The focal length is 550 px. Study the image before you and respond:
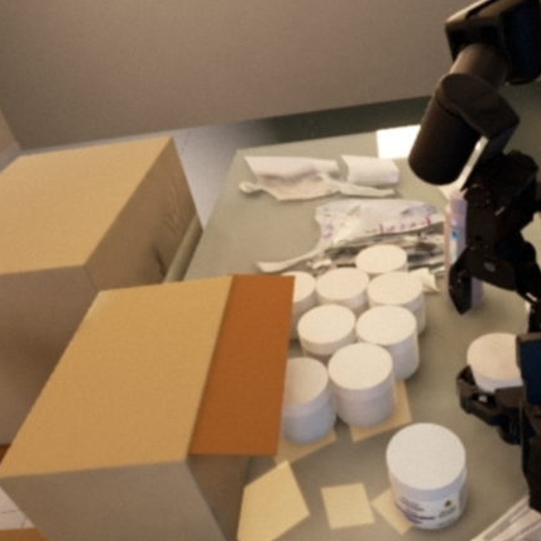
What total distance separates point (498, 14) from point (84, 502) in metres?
0.81

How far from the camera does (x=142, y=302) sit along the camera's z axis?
88.1 cm

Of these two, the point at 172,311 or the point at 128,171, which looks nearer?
the point at 172,311

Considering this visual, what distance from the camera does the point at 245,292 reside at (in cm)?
85.7

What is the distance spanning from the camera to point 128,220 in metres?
1.24

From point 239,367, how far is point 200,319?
121mm

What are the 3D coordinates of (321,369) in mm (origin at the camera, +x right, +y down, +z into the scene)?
(81, 155, 843)

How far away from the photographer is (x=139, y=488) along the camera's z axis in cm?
64.5

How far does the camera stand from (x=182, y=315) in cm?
83.0

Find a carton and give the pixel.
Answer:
[178, 381]

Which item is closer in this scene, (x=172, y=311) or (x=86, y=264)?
(x=172, y=311)

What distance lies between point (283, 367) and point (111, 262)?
564mm

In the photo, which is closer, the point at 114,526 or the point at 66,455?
the point at 66,455

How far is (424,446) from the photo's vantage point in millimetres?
685

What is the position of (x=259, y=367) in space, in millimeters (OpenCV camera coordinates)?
(-12, 127, 721)

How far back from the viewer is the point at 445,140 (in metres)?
0.63

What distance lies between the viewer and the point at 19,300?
3.664 feet

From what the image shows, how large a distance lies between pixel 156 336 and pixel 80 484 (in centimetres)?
22.0
